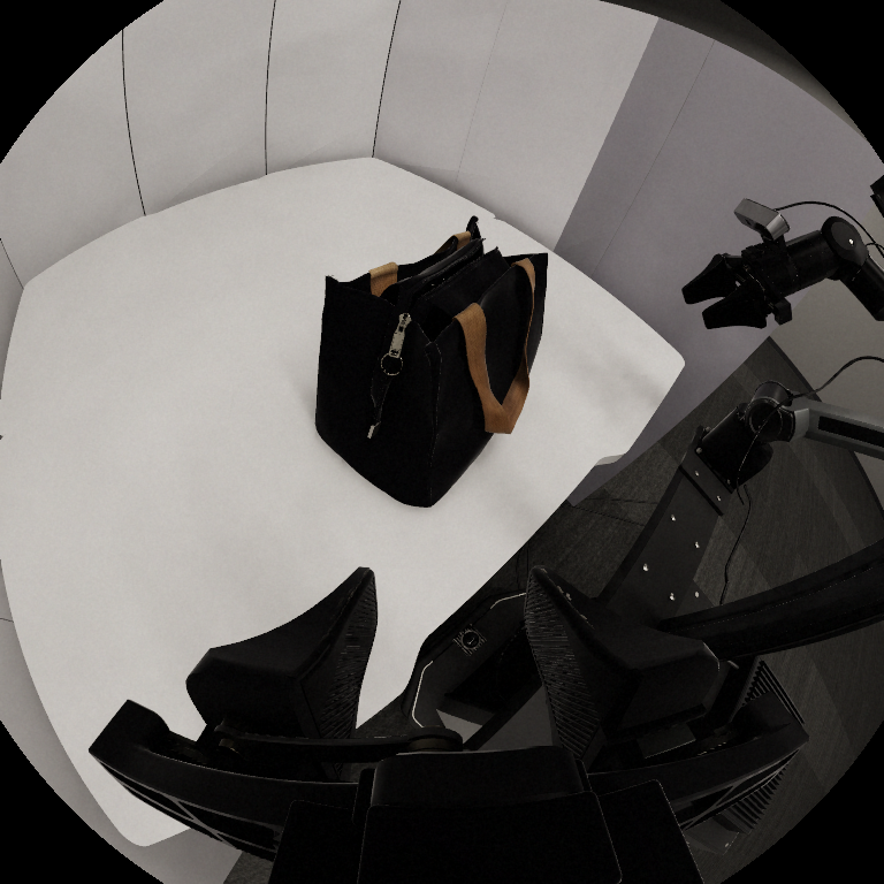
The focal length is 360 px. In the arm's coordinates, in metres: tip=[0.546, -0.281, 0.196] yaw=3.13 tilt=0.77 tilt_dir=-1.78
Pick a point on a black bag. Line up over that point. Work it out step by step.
Black bag: at (449, 343)
Where the gripper would land: (397, 622)
Offset right in the image ≈ 0.009 m
Offset up in the image ≈ 0.166 m
Image right, in the arm's axes = (cos(yaw), sin(yaw)) = (cos(3.13), sin(3.13)) = (-1.000, 0.012)
Image up, in the arm's axes = (-sin(yaw), cos(yaw)) = (-0.012, -1.000)
Move = offset right × image right + offset up × image up = 0.009 × (-1.000, 0.012) + 0.166 × (-0.012, -1.000) = (-0.011, -0.166) m
New position = tip + move = (0.546, -0.281) + (-0.011, -0.166) = (0.535, -0.447) m
Distance to move = √((-0.011)² + (-0.166)²) = 0.166 m
Already lined up (within 0.02 m)? 0.166 ≥ 0.02, so no
